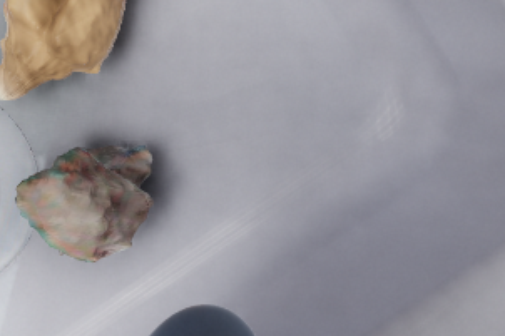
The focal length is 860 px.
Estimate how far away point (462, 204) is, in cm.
20.4
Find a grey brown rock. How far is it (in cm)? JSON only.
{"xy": [96, 201], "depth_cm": 21.2}
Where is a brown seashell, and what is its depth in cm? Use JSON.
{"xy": [77, 9], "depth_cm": 20.4}
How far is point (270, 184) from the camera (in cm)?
24.0
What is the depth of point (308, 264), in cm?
22.4
